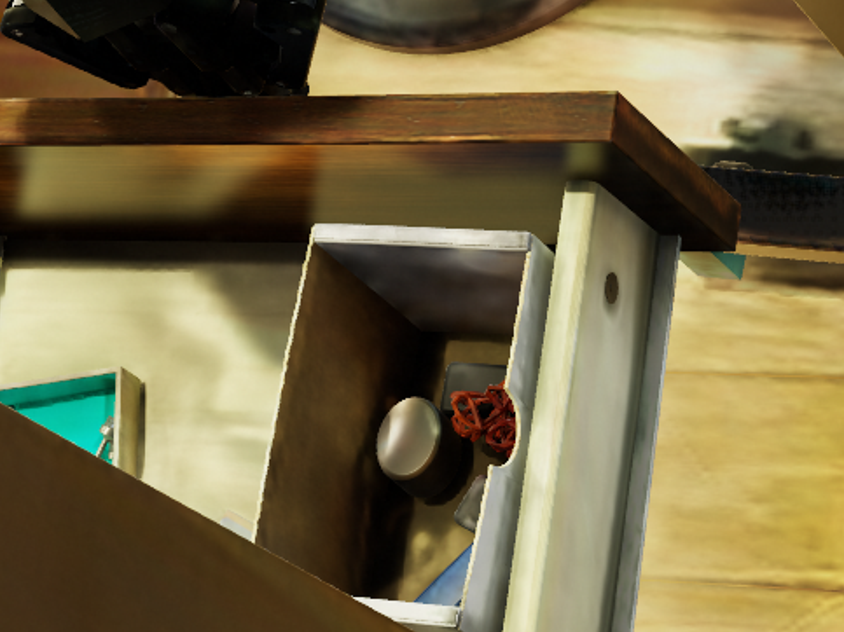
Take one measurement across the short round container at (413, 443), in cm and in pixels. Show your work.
True size ≈ 3.3 cm
Opposite edges: (386, 415), (450, 480)
Size in the image = √((450 − 386)² + (480 − 415)²) = 91 px
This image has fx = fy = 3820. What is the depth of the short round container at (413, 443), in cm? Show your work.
Depth = focal length × true size ÷ size in the image = 3820 × 3.3 ÷ 91 = 138.5 cm
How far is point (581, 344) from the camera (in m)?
1.328
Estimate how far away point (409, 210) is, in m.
1.408
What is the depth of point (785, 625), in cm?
238.5
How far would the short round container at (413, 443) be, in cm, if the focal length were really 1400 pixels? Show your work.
Depth = focal length × true size ÷ size in the image = 1400 × 3.3 ÷ 91 = 50.8 cm
